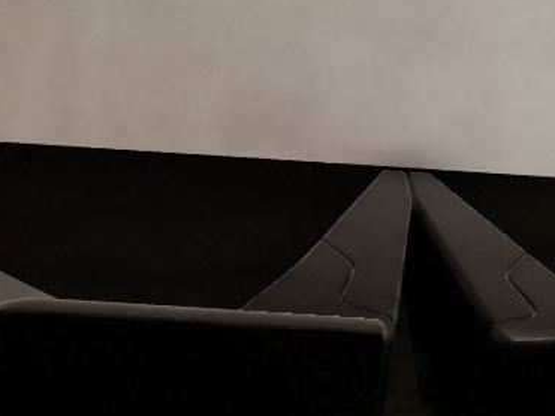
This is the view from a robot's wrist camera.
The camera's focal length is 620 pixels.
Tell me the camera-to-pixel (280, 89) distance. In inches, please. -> Close to 4.3 in.
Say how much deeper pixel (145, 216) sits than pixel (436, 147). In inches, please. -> Depth difference is 1.8 in.
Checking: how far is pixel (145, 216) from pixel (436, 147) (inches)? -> Best guess: 3.0 in.
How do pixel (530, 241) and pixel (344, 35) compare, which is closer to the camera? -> It looks like pixel (344, 35) is nearer.
